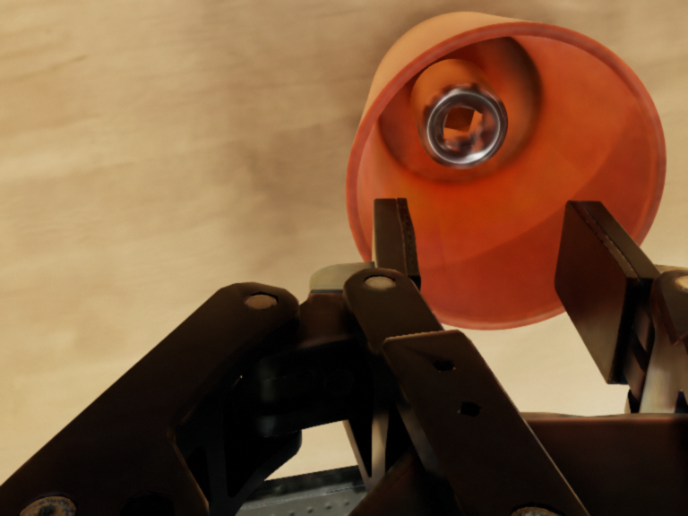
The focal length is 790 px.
1. my fingertips and the wrench socket, less than 10 centimeters apart? Yes or no?
Yes
2. How far must the arm move sideways so the gripper is aligned with point (361, 239)?
Left 2.5 centimeters
3. If I'm the end effector, what's the offset to point (313, 3) from my fingertips?
Left 3.8 centimeters, up 3.4 centimeters and forward 10.7 centimeters
4. What advance is still needed to bring the fingertips level with point (462, 204)?
Approximately 8.9 centimeters
5. How far is point (361, 239) beyond where the jaws currently end, along the gripper axis?
Approximately 2.3 centimeters
